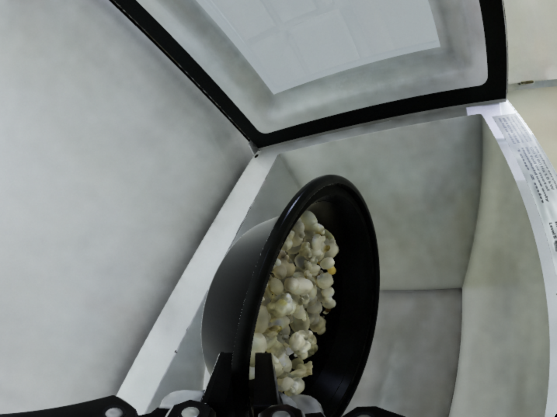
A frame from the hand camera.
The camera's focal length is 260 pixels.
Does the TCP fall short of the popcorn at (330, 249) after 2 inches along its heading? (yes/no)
Yes.
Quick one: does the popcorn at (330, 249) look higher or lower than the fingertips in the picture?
Higher.
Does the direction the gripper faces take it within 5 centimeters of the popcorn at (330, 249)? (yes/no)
No.
